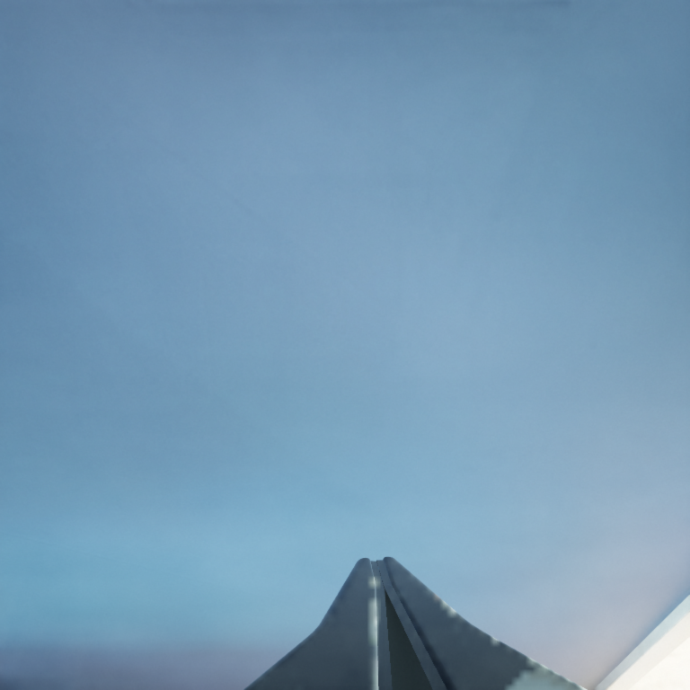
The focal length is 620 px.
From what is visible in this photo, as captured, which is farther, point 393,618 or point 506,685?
point 393,618

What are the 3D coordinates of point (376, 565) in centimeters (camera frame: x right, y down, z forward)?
(0.5, 3.2, 9.0)

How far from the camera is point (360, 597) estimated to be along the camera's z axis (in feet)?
0.227

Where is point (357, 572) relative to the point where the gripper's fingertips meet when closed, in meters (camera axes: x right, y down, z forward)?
(-0.003, -0.007, -0.015)

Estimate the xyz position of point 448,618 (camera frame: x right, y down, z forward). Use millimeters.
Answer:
(10, 27, 60)

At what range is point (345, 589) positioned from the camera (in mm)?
73

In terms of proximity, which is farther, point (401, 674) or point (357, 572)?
point (357, 572)

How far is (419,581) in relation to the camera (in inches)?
3.01

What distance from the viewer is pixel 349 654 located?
50 millimetres

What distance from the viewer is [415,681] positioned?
52 millimetres

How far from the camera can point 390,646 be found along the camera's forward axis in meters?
0.071

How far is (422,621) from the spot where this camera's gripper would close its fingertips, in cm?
4.0

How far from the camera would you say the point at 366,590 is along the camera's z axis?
0.072m

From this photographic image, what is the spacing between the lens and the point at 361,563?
89mm

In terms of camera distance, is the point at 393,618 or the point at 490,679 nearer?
the point at 490,679

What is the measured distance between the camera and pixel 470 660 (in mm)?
48

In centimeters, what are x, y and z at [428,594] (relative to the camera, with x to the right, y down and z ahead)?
(0.9, 2.8, 7.0)
